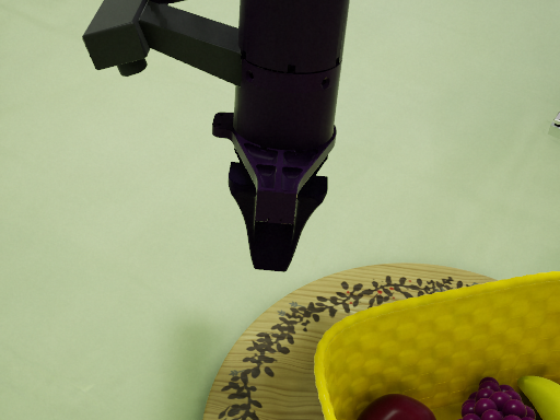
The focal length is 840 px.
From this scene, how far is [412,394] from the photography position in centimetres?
57.2

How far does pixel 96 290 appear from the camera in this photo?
661mm

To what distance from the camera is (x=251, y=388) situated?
589 millimetres

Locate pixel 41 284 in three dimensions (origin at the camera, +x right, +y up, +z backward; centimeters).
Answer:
(-18.9, -5.9, -66.4)

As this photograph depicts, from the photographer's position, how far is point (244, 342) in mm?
615

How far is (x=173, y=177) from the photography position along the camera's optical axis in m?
0.75

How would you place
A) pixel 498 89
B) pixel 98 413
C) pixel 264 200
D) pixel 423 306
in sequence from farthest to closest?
pixel 498 89 → pixel 98 413 → pixel 423 306 → pixel 264 200

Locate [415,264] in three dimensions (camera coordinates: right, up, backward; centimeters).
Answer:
(10.8, -4.3, -67.1)

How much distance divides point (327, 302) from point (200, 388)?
0.382ft

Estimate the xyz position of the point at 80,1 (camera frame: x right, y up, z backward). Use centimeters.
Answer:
(-22.2, 23.2, -93.6)

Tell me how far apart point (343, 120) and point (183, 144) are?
0.514 ft

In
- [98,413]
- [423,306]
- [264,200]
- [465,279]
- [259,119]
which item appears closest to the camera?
[264,200]

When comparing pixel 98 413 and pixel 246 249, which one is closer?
pixel 98 413

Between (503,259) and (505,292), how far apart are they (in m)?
0.16

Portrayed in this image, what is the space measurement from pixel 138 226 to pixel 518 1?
20.92 inches

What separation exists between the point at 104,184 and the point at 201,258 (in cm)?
12.3

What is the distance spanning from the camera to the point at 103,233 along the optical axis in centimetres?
70.2

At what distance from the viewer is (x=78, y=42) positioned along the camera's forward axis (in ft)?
2.90

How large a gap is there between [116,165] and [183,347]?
0.682 ft

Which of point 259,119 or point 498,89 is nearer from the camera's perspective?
point 259,119

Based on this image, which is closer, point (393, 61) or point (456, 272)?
point (456, 272)

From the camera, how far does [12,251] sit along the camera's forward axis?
0.69 meters

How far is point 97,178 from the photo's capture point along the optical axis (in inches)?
29.38
